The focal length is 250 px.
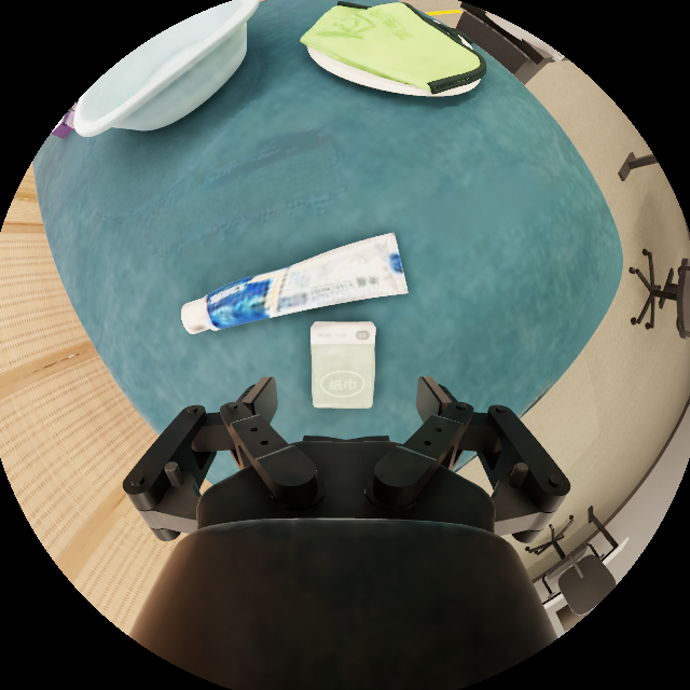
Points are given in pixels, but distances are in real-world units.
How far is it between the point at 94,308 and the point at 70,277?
94 millimetres

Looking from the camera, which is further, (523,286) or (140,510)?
(523,286)

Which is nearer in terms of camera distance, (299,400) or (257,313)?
(257,313)

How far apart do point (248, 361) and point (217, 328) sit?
5.0cm

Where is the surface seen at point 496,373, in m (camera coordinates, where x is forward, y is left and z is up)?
(0.233, -0.162, -0.031)

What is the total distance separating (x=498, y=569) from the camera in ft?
0.06

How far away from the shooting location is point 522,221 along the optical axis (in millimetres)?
193

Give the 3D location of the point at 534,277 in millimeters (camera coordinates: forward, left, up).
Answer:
(207, -202, 72)

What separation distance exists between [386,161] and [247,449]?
0.24 meters

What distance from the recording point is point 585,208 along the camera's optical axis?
7.11 inches

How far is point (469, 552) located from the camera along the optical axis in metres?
0.02

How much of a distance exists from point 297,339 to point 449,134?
26.1 centimetres

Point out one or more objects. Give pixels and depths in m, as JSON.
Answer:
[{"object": "small green package", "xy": [333, 349], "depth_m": 0.204}, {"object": "white plate", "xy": [328, 63], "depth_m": 0.135}, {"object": "green towel", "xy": [388, 65], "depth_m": 0.134}]

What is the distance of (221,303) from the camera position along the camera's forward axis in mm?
179

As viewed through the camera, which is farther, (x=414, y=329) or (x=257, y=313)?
(x=414, y=329)

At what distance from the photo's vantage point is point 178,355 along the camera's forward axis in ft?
0.76

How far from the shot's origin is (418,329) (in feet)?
0.73

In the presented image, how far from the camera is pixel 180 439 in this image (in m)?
0.07
